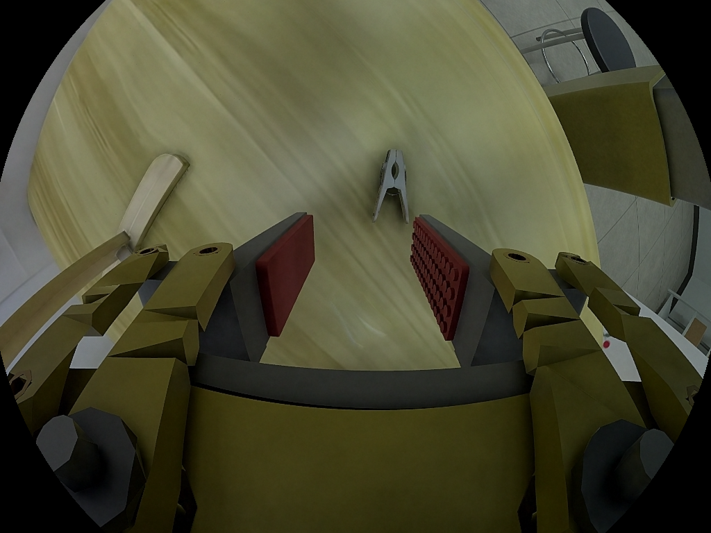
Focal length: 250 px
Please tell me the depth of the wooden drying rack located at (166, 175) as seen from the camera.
156 mm, roughly.
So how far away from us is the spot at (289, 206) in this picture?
Estimated at 183 mm.
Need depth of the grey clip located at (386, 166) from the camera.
Looks like 163 mm.
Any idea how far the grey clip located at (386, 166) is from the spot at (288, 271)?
It's about 123 mm.
